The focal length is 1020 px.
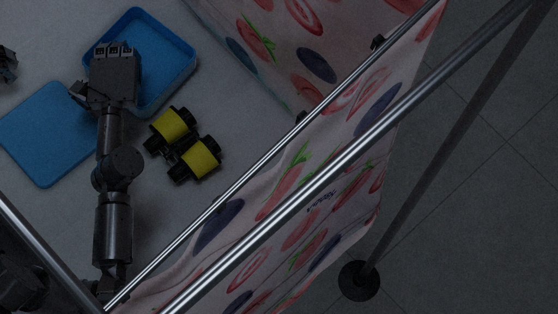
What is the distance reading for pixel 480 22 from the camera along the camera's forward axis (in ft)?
10.467

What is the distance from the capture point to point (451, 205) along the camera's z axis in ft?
9.770

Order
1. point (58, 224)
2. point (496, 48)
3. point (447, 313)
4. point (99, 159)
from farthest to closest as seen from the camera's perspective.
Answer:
1. point (496, 48)
2. point (447, 313)
3. point (58, 224)
4. point (99, 159)

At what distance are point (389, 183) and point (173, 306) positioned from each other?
2009 mm

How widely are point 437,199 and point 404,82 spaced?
1.513m

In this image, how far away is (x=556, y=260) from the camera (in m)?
2.945

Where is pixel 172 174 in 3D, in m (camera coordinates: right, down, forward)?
(-0.223, 0.037, 2.131)

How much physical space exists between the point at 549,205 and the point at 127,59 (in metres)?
1.486

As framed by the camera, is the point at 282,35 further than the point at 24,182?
No

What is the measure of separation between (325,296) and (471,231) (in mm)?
472

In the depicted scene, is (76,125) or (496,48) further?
(496,48)

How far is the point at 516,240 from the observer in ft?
9.702

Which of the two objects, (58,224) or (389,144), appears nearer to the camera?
(389,144)

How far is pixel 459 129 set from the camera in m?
1.739

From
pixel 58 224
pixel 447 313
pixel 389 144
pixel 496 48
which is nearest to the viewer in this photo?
pixel 389 144

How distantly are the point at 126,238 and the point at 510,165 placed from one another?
1.519 m

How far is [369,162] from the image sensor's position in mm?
1801

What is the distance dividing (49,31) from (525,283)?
1.525 meters

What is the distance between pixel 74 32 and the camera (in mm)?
2265

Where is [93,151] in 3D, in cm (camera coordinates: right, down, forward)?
(-39.6, -1.1, 216.7)

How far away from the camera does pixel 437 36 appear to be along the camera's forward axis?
316.2 cm

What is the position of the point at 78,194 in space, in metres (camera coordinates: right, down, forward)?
(-0.422, 0.079, 2.141)

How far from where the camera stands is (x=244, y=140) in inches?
86.94
